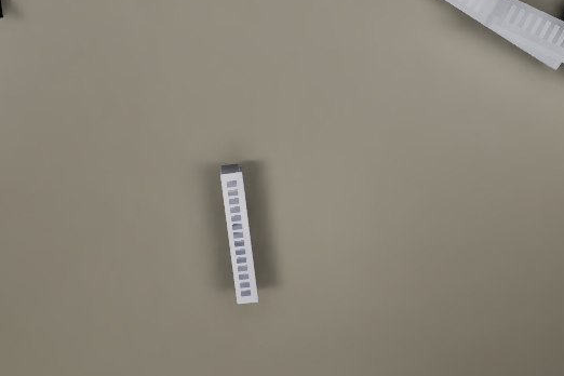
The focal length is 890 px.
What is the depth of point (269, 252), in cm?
20.6
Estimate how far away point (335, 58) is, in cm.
19.6
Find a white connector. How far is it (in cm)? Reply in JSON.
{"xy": [244, 273], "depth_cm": 20.2}
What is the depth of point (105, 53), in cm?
19.7
